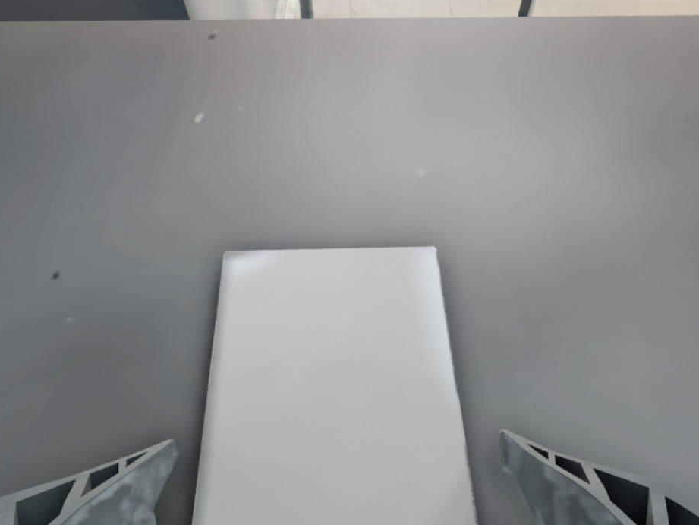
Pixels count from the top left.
1. Distance from the spot at pixel (x=152, y=159) to the spot at pixel (x=111, y=454), in inches?
4.3 inches.
2. So how much further back is the spot at pixel (x=146, y=263) than the spot at pixel (x=335, y=318), then, in inches?
0.8 inches.
3. Can you measure the spot at pixel (x=146, y=263) to the spot at pixel (x=182, y=508), in inches?
3.1 inches.
4. Need the closer of the spot at pixel (x=211, y=268) and the spot at pixel (x=481, y=39) to the camera.
The spot at pixel (x=211, y=268).
5. depth from camera for the spot at pixel (x=152, y=159)
[inches]
7.0 inches.
6. What distance separates the spot at pixel (x=111, y=454) from the camera, in inches?
4.9 inches.
7. does the spot at pixel (x=182, y=508) sit further than 9 inches away from the lens
No.
